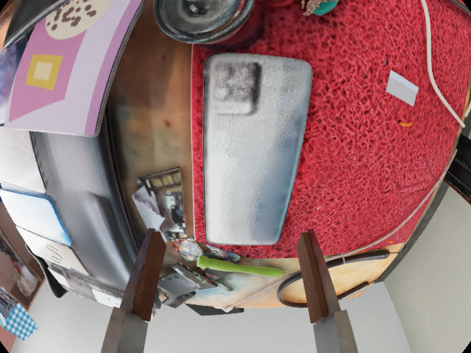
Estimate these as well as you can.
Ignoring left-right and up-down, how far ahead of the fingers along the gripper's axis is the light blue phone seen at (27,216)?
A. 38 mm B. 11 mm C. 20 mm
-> A.
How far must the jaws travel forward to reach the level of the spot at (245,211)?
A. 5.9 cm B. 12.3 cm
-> A.
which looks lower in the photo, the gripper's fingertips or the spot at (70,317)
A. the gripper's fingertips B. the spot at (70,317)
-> B.
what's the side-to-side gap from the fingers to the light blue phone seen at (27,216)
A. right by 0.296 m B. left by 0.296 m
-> B.
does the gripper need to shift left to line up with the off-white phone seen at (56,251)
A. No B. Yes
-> B.
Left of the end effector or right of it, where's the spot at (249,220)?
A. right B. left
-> A.
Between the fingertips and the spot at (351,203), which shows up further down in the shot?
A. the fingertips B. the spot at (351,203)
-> A.
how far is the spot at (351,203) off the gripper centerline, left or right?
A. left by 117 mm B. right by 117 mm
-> B.
